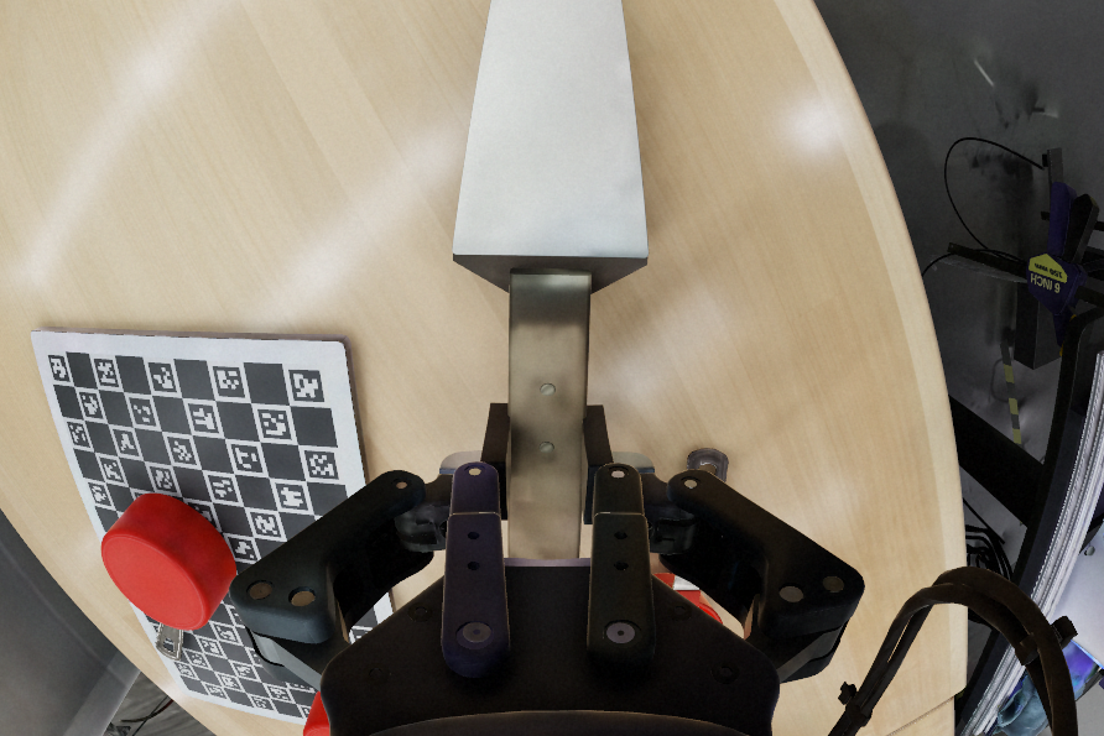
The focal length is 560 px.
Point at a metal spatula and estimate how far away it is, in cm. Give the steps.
Location: (539, 141)
Endpoints: (452, 238), (648, 238)
Size in the image = 648 − 452 = 196 px
Actual size ≈ 6.0 cm
Depth = focal length × actual size / size in the image = 560 × 6.0 / 196 = 17.1 cm
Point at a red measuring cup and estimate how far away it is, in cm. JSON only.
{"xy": [139, 549], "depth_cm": 20.5}
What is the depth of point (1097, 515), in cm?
32.5
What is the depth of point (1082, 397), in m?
0.310
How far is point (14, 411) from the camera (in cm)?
23.6
